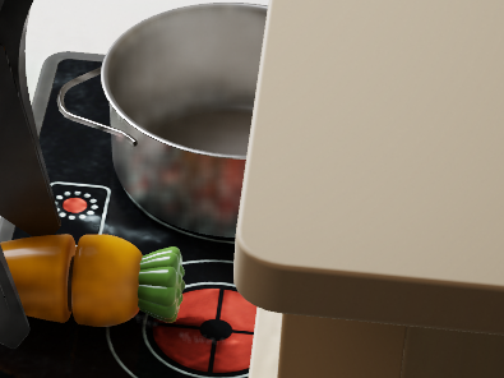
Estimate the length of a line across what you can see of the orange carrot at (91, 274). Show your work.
Real size ≈ 3.7 cm
Endpoints: (90, 325), (93, 235)
Size in pixels = √((93 - 90)² + (325 - 235)²) = 90 px
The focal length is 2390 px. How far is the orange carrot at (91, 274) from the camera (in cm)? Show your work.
Depth = focal length · real size / size in pixels = 2390 · 3.7 / 90 = 98.3 cm
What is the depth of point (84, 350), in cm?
98.5
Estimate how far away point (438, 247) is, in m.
0.41
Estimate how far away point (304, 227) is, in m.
0.41
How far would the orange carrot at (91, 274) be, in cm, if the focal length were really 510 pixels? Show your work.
Depth = focal length · real size / size in pixels = 510 · 3.7 / 90 = 21.0 cm
